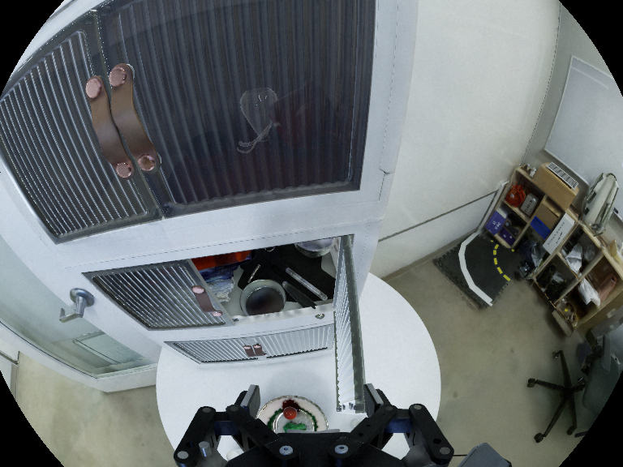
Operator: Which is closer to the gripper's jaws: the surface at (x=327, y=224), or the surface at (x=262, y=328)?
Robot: the surface at (x=327, y=224)
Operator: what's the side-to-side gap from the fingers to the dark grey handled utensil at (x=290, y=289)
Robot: left: 1.6 inches
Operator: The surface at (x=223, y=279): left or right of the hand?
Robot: left
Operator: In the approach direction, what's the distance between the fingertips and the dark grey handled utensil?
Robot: 10.8 inches
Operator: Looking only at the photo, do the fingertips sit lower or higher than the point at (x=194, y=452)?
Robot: higher
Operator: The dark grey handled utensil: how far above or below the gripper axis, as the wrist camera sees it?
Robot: up: 2.3 inches
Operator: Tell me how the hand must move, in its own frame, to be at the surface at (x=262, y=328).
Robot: left: 3.7 inches, down: 0.7 inches and forward: 9.8 inches
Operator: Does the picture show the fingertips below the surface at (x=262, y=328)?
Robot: yes
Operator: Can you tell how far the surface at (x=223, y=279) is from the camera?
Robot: 16.6 inches
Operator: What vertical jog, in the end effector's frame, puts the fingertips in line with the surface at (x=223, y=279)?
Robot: up: 3.1 inches
